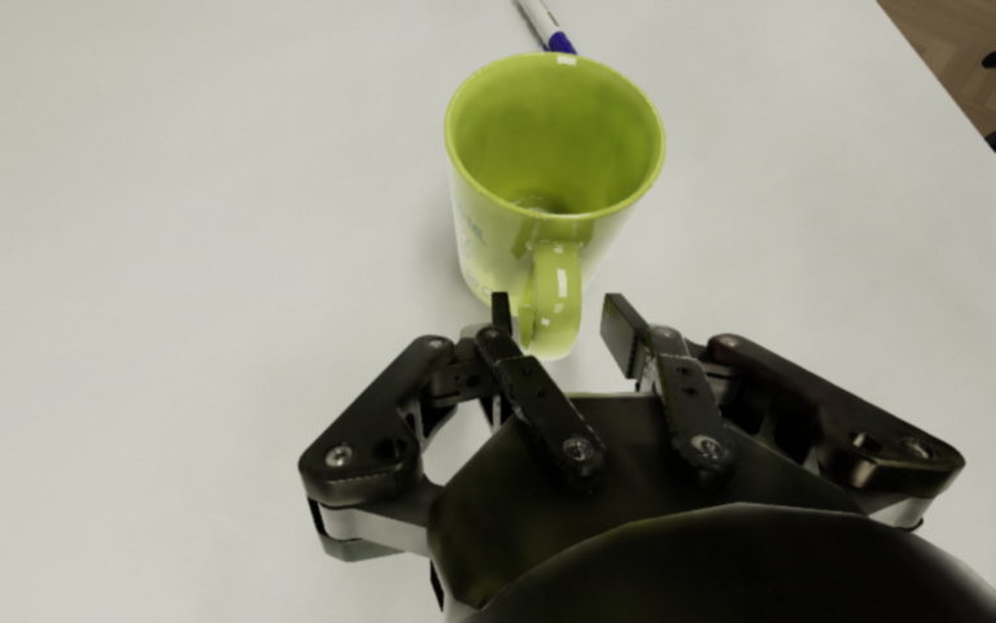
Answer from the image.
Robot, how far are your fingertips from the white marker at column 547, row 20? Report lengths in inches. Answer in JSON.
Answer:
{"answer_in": 10.2}
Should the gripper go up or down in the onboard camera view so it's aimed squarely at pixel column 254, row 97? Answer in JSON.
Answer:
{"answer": "up"}
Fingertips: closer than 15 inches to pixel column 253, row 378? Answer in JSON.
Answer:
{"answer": true}
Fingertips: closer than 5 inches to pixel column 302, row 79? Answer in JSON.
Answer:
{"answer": false}
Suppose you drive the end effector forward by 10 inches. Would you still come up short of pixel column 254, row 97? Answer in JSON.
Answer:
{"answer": false}
